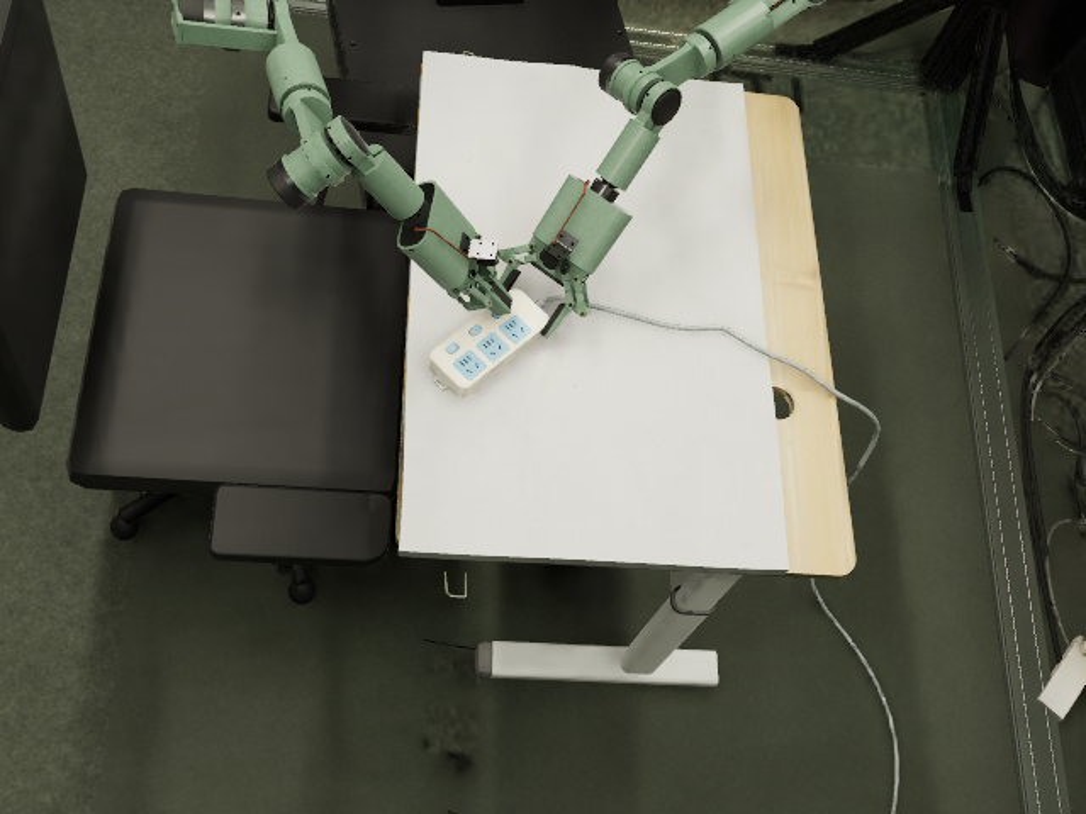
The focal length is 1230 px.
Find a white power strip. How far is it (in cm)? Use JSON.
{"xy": [487, 334], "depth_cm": 160.2}
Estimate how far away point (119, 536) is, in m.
2.046
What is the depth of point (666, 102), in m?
1.543
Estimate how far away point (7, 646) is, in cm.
196.8
